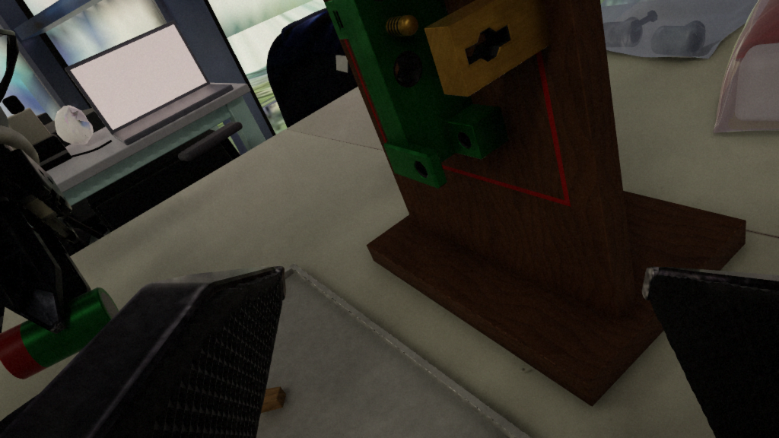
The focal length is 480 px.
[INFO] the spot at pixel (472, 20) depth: 14 centimeters
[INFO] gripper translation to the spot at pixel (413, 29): left 0 centimeters; up 4 centimeters; forward 11 centimeters
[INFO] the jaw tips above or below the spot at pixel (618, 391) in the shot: above
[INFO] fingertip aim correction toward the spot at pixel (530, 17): right 3 centimeters; up 4 centimeters
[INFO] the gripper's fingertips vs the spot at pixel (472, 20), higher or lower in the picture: lower
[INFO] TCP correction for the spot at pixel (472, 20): right 1 centimeter; up 4 centimeters
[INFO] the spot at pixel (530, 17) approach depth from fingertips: 9 centimeters
